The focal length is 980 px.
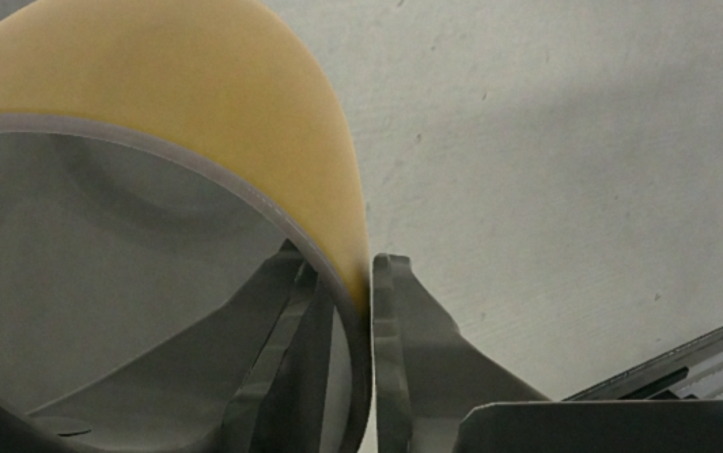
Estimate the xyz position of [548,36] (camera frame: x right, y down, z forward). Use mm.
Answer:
(85, -87, 441)

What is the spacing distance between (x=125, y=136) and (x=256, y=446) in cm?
4.6

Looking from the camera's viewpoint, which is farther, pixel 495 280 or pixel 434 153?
pixel 495 280

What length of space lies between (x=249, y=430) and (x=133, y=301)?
0.134 m

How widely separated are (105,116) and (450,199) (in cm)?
34.8

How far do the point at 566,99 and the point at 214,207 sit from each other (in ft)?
0.936

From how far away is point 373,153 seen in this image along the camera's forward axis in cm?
40.9

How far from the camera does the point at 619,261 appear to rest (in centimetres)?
57.2

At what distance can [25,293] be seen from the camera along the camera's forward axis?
194 mm

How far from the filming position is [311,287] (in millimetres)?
119

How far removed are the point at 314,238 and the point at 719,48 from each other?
469 mm

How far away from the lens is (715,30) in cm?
52.0

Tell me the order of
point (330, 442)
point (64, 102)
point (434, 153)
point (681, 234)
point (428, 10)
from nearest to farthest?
point (64, 102), point (330, 442), point (428, 10), point (434, 153), point (681, 234)

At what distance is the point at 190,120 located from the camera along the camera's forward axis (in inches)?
4.72

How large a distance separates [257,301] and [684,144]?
488 millimetres

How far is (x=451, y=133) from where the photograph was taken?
0.433 metres

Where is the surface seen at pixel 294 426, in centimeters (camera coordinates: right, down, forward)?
(-0.7, 2.2, 10.8)

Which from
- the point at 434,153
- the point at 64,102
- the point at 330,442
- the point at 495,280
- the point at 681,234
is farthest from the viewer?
the point at 681,234

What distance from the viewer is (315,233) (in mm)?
121

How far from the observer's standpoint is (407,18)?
38.6 cm

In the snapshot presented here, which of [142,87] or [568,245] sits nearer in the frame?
[142,87]

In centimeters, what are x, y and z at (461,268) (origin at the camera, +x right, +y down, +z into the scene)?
(5.0, 2.1, 48.3)

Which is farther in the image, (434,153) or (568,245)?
(568,245)
